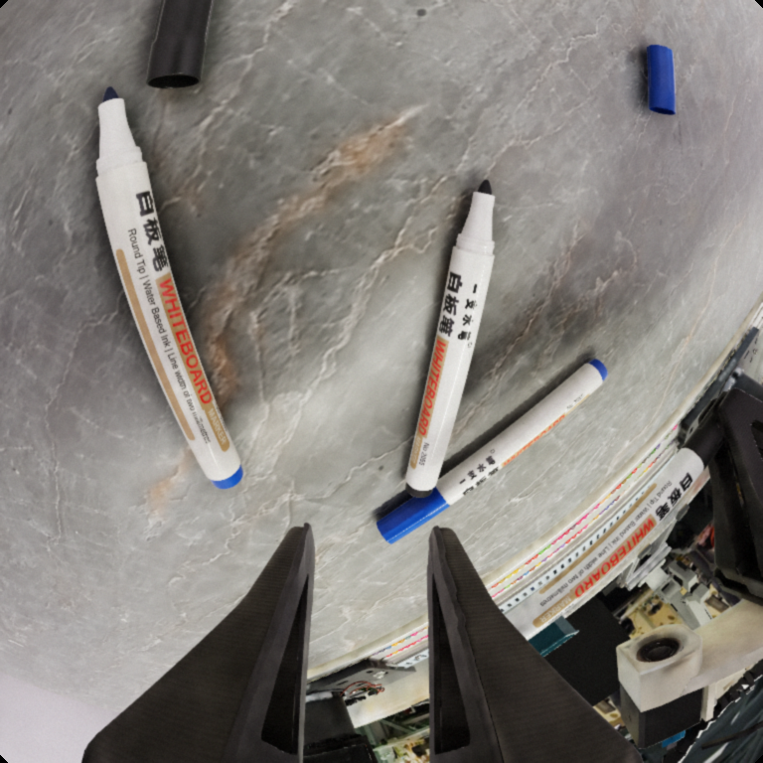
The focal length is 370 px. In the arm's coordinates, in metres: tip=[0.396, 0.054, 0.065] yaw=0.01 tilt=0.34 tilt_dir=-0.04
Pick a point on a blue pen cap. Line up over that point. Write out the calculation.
Blue pen cap: pixel (414, 512)
Going straight down, the gripper lands at: (325, 438)
Error right in the picture ~ 0.037 m
Error up in the picture ~ -0.045 m
Picture right, in the arm's axes = (cos(yaw), sin(yaw)) = (cos(0.01), sin(0.01)) = (1.000, 0.010)
Picture up, in the arm's axes = (-sin(yaw), cos(yaw)) = (-0.010, 1.000)
Move = error right * picture right + error up * picture up = 0.037 * (1.000, 0.010) + (-0.045) * (-0.010, 1.000) = (0.037, -0.045) m
Target = tip + move = (0.396, 0.054) + (0.037, -0.045) = (0.433, 0.009) m
Length of the move = sqrt(0.037**2 + (-0.045)**2) = 0.058 m
Lined up before the move (within 0.02 m)? 0.058 >= 0.02, so no
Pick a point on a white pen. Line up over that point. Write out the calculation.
White pen: pixel (181, 356)
Going straight down, the gripper lands at: (325, 438)
Error right in the picture ~ -0.043 m
Error up in the picture ~ 0.046 m
Picture right, in the arm's axes = (cos(yaw), sin(yaw)) = (cos(0.01), sin(0.01)) = (1.000, 0.010)
Picture up, in the arm's axes = (-sin(yaw), cos(yaw)) = (-0.010, 1.000)
Move = error right * picture right + error up * picture up = -0.043 * (1.000, 0.010) + 0.046 * (-0.010, 1.000) = (-0.043, 0.046) m
Target = tip + move = (0.396, 0.054) + (-0.043, 0.046) = (0.353, 0.100) m
Length of the move = sqrt((-0.043)**2 + 0.046**2) = 0.063 m
Lined up before the move (within 0.02 m)? 0.063 >= 0.02, so no
